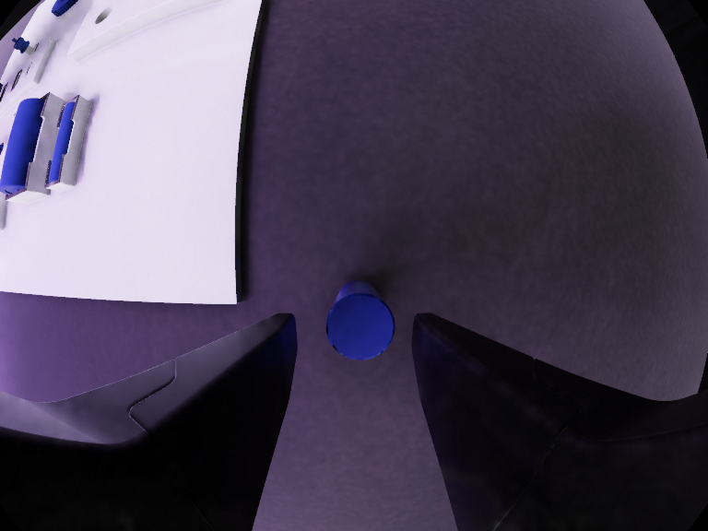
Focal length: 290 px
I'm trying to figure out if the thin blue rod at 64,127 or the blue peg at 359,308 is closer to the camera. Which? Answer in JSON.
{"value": "blue peg"}
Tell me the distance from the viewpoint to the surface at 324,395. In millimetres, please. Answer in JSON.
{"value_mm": 116}
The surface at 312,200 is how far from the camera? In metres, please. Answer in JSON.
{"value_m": 0.115}
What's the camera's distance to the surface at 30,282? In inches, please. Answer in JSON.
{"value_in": 4.3}
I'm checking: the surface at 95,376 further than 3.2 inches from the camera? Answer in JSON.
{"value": true}
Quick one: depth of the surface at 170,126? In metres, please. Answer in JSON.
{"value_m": 0.108}
